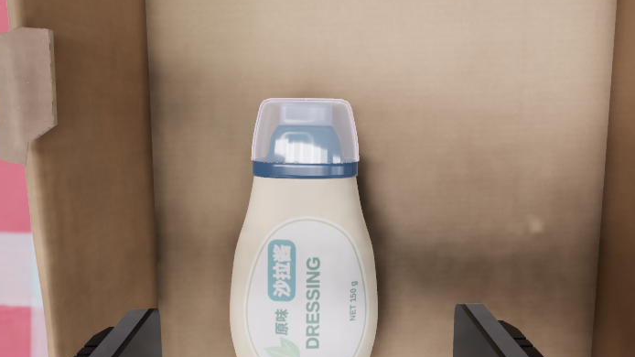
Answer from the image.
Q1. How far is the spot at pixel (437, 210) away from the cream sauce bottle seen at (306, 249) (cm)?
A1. 8.1

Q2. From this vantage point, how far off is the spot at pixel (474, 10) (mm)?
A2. 256

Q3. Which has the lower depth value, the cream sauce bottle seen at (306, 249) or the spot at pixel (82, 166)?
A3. spot at pixel (82, 166)

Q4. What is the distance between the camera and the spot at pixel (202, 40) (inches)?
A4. 10.1

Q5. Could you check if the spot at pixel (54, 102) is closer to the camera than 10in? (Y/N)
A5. Y.

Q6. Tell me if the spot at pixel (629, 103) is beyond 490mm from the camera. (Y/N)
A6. N.

